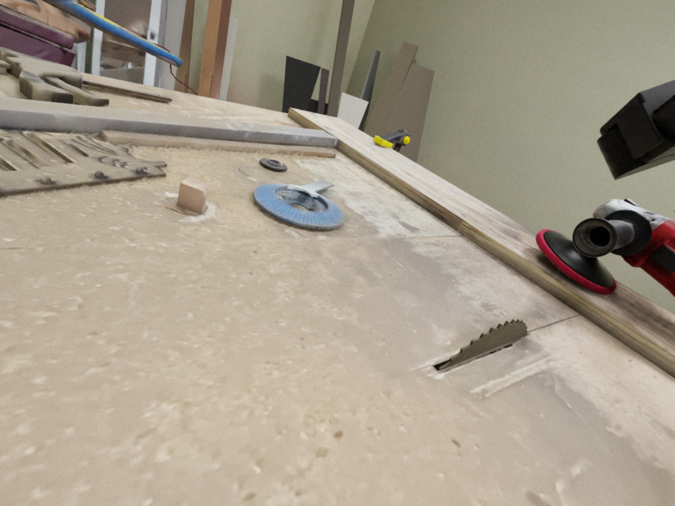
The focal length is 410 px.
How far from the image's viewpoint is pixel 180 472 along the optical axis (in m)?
0.184

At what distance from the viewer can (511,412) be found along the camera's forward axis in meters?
0.292

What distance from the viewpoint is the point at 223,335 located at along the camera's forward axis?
0.267 metres

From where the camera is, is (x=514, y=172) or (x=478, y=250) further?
(x=514, y=172)

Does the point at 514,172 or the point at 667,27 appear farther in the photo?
the point at 514,172

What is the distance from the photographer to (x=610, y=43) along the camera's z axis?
1.869 metres

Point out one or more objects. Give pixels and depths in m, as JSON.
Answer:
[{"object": "saw blade", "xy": [490, 343], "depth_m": 0.343}, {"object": "long wooden board", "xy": [418, 184], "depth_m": 0.689}, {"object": "small wooden block", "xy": [197, 190], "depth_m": 0.387}, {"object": "dusty bar clamp", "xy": [38, 74], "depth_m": 0.543}, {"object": "long brown wooden stick", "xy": [167, 140], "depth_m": 0.519}, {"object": "blue flap disc", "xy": [322, 206], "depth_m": 0.500}]

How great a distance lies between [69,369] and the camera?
21.0 centimetres

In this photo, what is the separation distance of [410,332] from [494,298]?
0.154m

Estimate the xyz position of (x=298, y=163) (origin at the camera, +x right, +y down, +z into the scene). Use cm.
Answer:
(-6.0, -14.0, 64.6)

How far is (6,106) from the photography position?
1.371 feet

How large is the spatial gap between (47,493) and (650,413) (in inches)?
16.69

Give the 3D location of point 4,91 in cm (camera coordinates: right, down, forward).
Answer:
(-41.5, -20.2, 51.4)

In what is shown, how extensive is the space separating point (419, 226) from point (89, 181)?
0.393 metres

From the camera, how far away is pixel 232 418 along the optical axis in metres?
0.216

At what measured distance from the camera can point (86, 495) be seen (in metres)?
0.164

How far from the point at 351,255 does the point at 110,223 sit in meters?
0.220

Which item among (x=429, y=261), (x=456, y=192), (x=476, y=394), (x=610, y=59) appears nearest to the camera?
(x=476, y=394)
